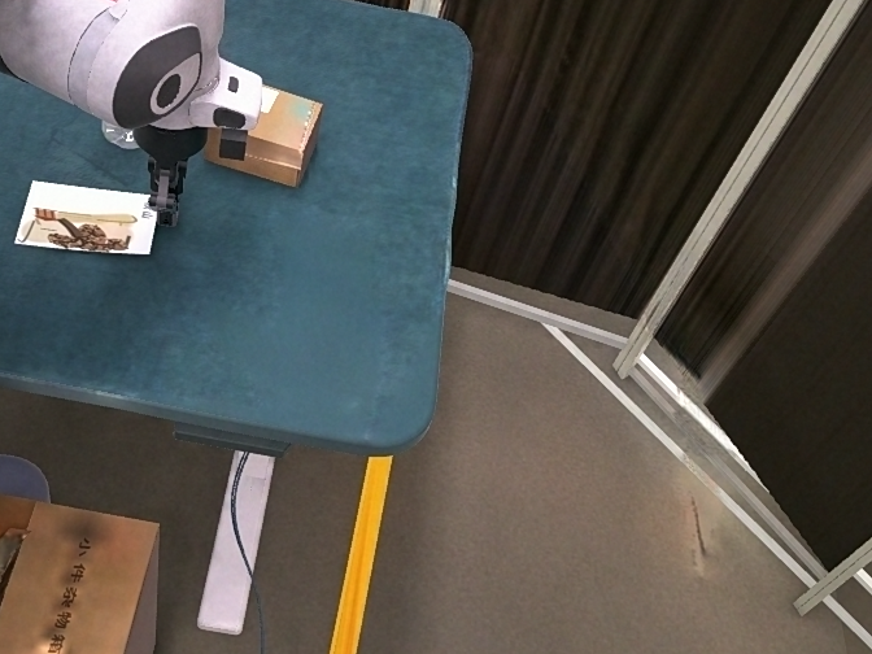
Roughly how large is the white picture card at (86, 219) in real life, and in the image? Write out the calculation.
Actual size ≈ 14.1 cm
Edge pixels: (23, 212), (154, 228)
Size in the image = √((154 − 23)² + (228 − 212)²) = 132 px
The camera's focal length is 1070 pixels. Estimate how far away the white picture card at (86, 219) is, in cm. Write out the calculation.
Distance from the camera = focal length × actual size / size in the image = 1070 × 14.1 / 132 = 114.3 cm
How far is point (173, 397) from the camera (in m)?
1.046
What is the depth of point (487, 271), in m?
2.017
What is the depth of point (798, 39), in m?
1.499
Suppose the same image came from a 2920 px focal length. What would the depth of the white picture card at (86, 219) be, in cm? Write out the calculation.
Distance from the camera = focal length × actual size / size in the image = 2920 × 14.1 / 132 = 311.9 cm
